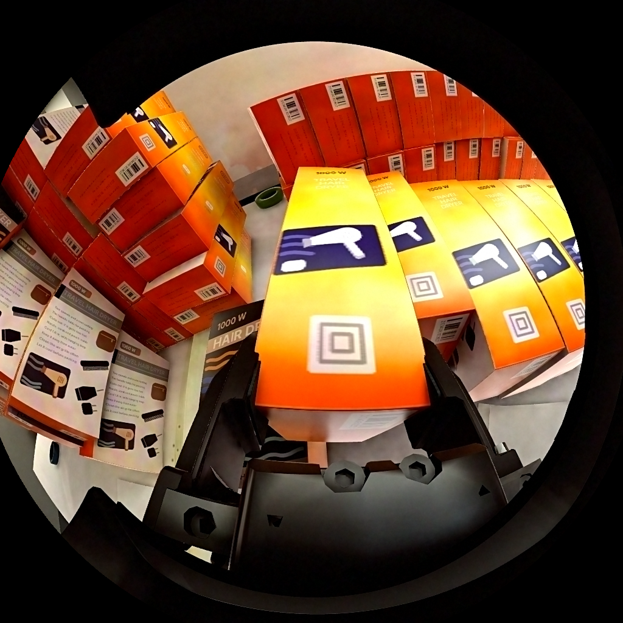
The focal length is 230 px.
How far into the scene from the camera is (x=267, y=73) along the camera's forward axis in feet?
0.947

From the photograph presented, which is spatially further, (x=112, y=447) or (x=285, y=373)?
(x=112, y=447)

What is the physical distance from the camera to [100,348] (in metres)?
0.201

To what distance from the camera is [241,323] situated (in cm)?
23.5

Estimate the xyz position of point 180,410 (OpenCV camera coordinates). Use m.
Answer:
(-0.189, 0.143, 0.276)

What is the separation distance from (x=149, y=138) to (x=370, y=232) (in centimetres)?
24.0

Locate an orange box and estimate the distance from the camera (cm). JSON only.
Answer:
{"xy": [564, 297], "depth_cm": 8.4}

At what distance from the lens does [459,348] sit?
139 millimetres

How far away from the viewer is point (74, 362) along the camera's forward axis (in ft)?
0.509

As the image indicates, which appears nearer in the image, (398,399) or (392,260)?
(398,399)

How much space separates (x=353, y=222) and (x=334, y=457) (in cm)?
19.5

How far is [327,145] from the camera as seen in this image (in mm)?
228

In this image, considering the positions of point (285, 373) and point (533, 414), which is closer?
point (285, 373)

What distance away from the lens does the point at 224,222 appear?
11.31 inches

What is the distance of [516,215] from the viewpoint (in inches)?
5.04

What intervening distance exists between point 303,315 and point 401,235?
0.382ft

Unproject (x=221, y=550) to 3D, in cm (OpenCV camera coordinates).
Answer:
(-1.3, 3.5, 1.9)

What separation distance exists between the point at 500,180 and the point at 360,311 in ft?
0.790
